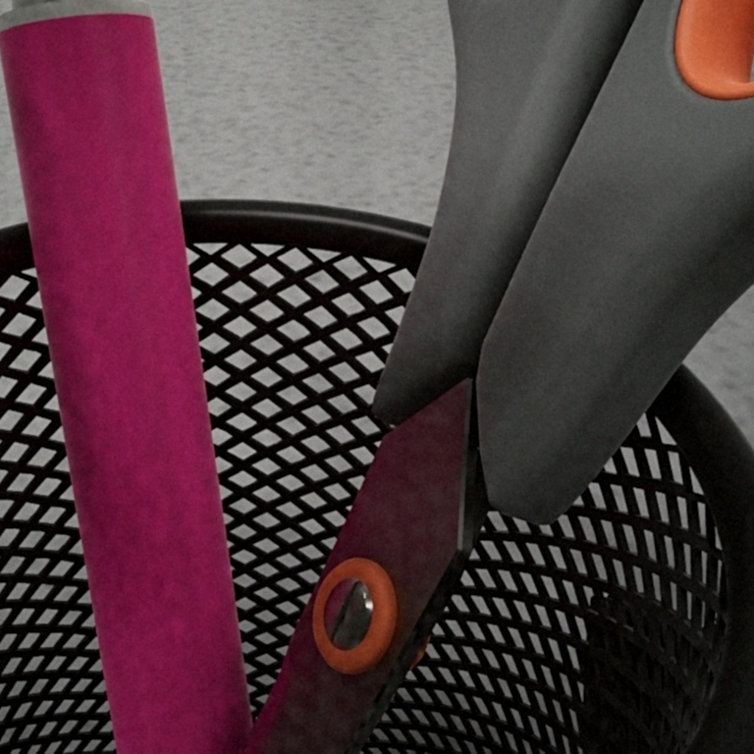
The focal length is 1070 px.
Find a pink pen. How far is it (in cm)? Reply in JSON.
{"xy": [120, 118], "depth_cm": 10.3}
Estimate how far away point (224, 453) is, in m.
0.14
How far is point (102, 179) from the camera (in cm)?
10.3
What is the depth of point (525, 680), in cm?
13.3
